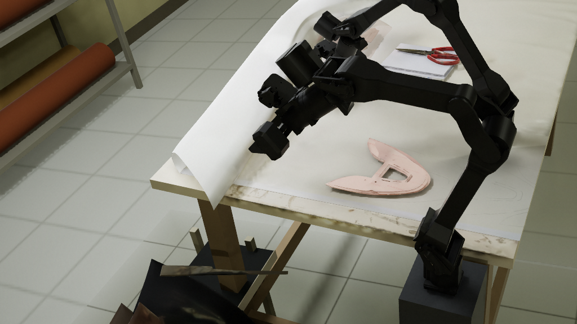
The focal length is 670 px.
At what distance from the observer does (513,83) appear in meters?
1.86

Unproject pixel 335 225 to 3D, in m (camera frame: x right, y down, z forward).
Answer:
(0.106, 0.143, 1.502)

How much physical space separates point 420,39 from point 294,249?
849mm

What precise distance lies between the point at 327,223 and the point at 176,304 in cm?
56.7

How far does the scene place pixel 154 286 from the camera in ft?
6.11

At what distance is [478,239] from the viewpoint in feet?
4.56

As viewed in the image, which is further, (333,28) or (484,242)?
(333,28)

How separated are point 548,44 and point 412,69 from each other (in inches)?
16.88

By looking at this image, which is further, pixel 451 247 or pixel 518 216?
pixel 518 216

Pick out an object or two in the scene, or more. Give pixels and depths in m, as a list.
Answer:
- red handled scissors (435,50): 2.015 m

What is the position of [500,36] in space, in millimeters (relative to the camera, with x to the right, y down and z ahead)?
(662, -392, 2084)

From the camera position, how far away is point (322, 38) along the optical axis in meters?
2.23

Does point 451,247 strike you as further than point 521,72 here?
No

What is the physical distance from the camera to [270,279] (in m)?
2.23

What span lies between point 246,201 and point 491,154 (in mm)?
698

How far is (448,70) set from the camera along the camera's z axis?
194.5cm

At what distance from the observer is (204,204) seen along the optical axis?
5.953 feet

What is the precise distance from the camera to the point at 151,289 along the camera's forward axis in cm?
185.0
